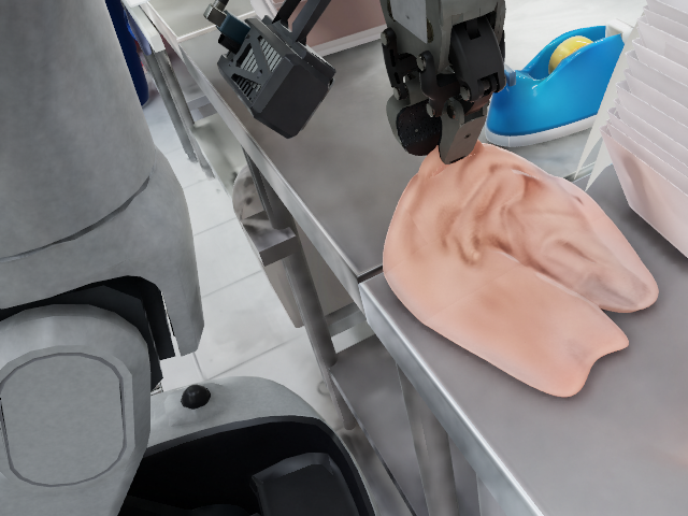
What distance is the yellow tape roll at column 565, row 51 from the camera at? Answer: 46.2 cm
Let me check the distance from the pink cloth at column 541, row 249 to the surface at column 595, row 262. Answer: 3.2 cm
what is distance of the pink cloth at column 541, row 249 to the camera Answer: 38.3 cm
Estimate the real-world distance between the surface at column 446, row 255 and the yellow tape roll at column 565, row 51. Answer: 20.1 cm
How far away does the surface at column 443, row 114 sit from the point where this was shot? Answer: 34.7 cm
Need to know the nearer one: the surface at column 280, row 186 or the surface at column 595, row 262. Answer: the surface at column 595, row 262
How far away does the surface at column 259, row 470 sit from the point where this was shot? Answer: 103.3 cm
